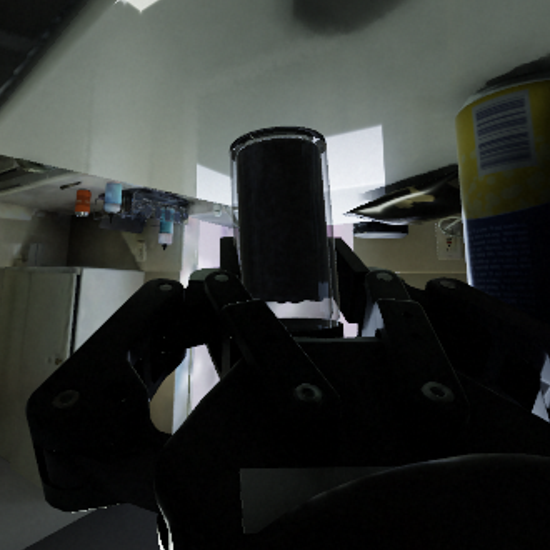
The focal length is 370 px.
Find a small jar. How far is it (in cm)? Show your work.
Location: (274, 174)
Edges: (233, 233), (333, 225)
Span in the image = sqrt((333 - 233)^2 + (233 - 225)^2) = 100 px
Real span ≈ 4.0 cm
Depth = focal length * real span / span in the image = 370 * 4.0 / 100 = 14.8 cm
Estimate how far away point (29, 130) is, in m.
0.256
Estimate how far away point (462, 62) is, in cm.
16.8
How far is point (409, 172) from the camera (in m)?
0.332
